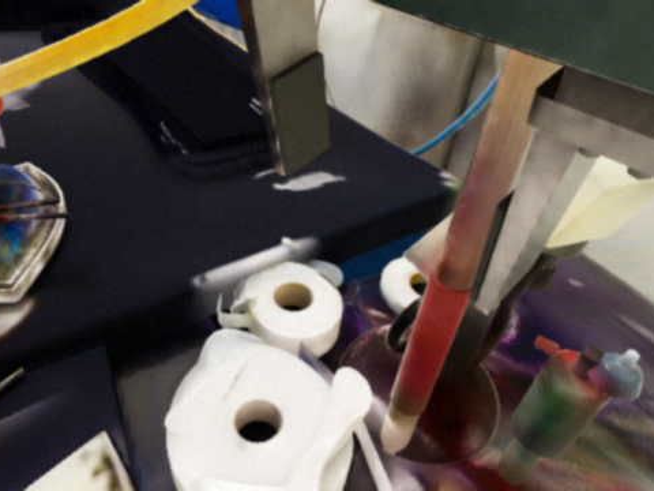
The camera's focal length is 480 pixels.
The picture puts the white tape roll at (255,298) at a depth of 426 millimeters.
The picture puts the steam iron at (4,217) at a depth of 382 millimeters.
The picture puts the large white roll at (241,370) at a depth of 369 millimeters.
The picture puts the yellow hoses at (47,59) at a depth of 166 millimeters.
The picture puts pixel (166,128) at a depth of 603 millimeters.
The picture puts pixel (210,242) at a depth of 466 millimeters.
Of the pair pixel (274,338) and pixel (130,45), the one farther out is pixel (130,45).
